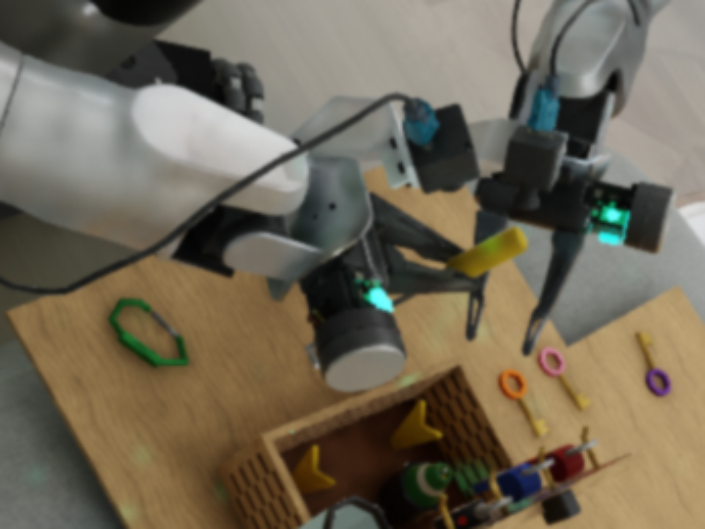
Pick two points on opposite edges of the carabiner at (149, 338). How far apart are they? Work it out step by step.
Real size ≈ 5.3 cm
Edge pixels: (115, 306), (178, 365)
Apparent size = √((178 - 115)² + (365 - 306)²) = 86 px
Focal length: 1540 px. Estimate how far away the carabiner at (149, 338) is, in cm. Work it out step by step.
Depth = focal length · real size / apparent size = 1540 · 5.3 / 86 = 94.9 cm
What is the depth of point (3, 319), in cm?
136.0
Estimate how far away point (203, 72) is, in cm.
145.1
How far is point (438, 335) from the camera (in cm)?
109.0
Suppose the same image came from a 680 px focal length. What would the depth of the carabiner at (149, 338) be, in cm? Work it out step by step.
Depth = focal length · real size / apparent size = 680 · 5.3 / 86 = 41.9 cm
